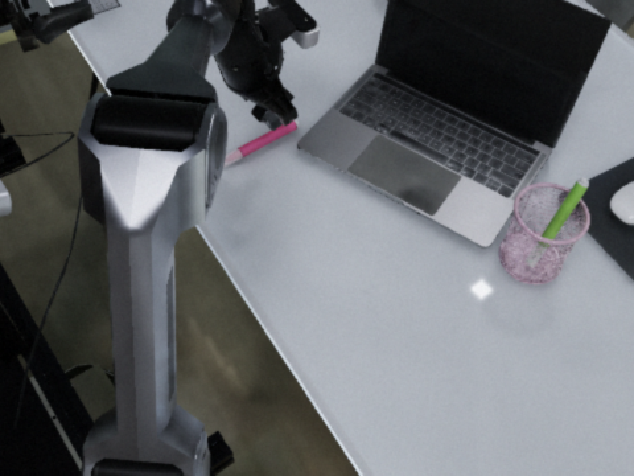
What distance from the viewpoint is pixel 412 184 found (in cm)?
95.6

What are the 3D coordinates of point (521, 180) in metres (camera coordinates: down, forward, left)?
(-0.077, 0.966, -0.273)

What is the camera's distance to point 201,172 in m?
0.520

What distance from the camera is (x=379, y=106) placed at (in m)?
1.037

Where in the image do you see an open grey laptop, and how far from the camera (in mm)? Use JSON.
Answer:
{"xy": [460, 132], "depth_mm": 1012}

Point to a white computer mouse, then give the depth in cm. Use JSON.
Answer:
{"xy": [633, 212], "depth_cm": 92.1}

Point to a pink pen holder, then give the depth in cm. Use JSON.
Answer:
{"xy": [513, 257], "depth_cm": 90.3}

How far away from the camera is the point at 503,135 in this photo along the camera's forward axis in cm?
101.2

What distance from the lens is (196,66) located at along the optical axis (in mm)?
575

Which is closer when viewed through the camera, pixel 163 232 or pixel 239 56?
pixel 163 232

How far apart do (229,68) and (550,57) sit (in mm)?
416

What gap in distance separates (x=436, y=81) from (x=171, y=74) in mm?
571

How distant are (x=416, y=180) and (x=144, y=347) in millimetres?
514

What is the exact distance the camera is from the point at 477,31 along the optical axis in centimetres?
96.7

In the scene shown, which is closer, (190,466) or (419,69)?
(190,466)

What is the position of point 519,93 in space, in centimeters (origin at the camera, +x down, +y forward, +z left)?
(-19.7, 98.2, -27.5)

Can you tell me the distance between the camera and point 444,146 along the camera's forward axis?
0.997 metres

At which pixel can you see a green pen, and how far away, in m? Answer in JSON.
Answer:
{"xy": [551, 234], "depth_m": 0.858}

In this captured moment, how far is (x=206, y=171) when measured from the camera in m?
0.524

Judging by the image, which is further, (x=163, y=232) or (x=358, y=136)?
(x=358, y=136)

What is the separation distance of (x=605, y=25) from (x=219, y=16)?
0.488 meters
